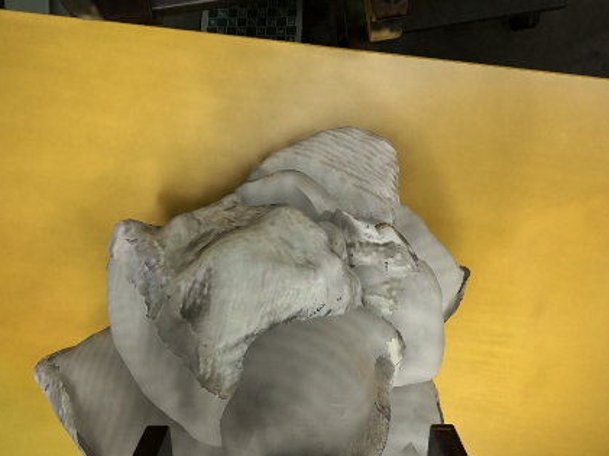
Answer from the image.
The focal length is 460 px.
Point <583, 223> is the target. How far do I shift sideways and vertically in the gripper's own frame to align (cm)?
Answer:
16.0cm right, 4.0cm up.
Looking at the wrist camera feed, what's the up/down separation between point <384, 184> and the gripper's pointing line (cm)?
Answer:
6.9cm up.
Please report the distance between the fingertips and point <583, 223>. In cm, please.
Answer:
About 20.3cm.
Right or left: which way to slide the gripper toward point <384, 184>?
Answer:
Right.
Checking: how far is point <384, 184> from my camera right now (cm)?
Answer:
About 21.6cm.
